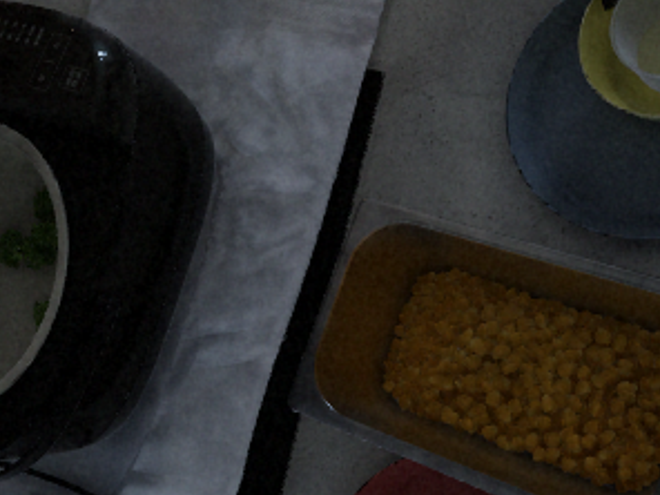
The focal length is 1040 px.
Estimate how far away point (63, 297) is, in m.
0.754
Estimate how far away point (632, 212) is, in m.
0.724
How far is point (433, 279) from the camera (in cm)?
78.0
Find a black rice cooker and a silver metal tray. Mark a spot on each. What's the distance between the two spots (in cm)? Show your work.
Black rice cooker: pixel (137, 270), depth ≈ 79.2 cm
Silver metal tray: pixel (360, 311), depth ≈ 75.2 cm
Difference across the image ≈ 16.8 cm
Depth difference = 79.2 - 75.2 = 4.0 cm
Distance = sqrt(difference across the image^2 + depth difference^2) = sqrt(16.8^2 + 4.0^2) = 17.3 cm
